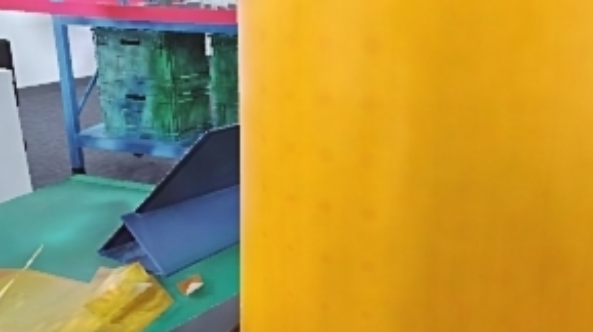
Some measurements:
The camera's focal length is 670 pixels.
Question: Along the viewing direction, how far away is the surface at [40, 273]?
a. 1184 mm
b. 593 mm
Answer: b

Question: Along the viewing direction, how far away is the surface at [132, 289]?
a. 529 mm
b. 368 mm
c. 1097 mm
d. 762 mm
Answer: a

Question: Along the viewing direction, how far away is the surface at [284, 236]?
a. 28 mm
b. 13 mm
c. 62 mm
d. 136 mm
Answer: c

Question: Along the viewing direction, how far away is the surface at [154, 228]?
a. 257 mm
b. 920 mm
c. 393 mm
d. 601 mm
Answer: d

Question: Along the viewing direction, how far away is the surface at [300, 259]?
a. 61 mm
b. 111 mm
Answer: a

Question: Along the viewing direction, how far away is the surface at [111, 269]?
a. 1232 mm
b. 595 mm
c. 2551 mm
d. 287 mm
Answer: b

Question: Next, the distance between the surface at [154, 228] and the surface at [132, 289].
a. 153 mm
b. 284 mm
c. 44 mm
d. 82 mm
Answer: d

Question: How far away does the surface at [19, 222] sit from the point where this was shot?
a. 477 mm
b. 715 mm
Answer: b

